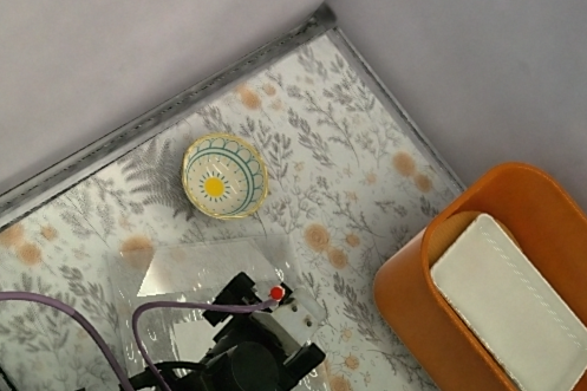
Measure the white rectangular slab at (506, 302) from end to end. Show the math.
True size: about 24.8 cm
Endpoints: (454, 242), (575, 383)
Apparent size = sqrt((575 - 454)^2 + (383 - 242)^2) = 186 px
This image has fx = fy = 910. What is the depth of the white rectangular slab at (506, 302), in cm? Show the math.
Distance = focal length * true size / apparent size = 910 * 24.8 / 186 = 121.3 cm
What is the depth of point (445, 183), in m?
1.411
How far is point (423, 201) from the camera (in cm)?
136.7
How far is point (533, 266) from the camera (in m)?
1.277
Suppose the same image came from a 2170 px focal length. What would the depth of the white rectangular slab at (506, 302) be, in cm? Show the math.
Distance = focal length * true size / apparent size = 2170 * 24.8 / 186 = 289.3 cm
